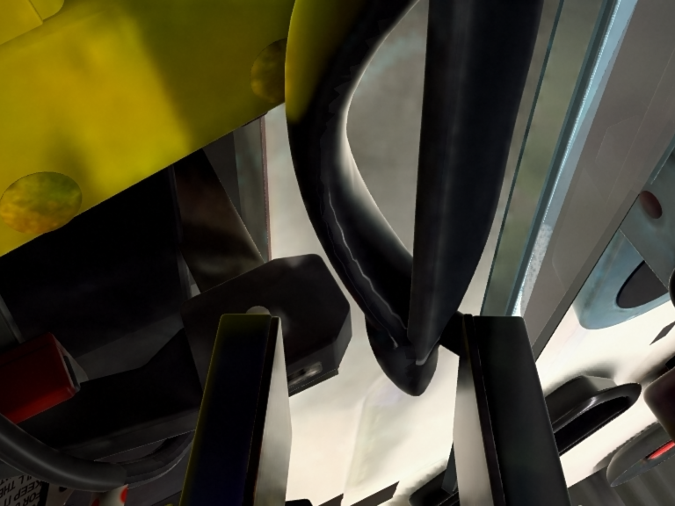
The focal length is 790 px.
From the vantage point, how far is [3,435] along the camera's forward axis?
155mm

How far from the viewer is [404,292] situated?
0.139 metres

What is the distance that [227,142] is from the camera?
142.7 centimetres

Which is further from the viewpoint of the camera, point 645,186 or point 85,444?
point 645,186

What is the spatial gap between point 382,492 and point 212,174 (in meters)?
0.511

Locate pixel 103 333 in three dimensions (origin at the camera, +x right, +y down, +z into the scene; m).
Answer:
(-0.068, 0.023, 0.232)

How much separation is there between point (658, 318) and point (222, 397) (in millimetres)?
641

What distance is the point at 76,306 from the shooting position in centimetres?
21.5

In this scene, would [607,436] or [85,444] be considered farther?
[607,436]

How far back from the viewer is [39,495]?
0.647ft

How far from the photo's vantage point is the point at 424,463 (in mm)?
668

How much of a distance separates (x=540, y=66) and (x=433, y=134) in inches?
7.65

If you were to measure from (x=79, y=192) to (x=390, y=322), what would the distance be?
5.6 centimetres

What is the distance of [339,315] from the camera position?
0.642ft

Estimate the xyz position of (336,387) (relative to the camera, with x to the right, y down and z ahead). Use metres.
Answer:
(-0.001, 0.072, 0.423)

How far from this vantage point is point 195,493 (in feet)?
0.235

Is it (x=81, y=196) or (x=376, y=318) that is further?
(x=376, y=318)

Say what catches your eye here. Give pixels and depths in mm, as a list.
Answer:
- black rectangular pan (584, 404): 649 mm
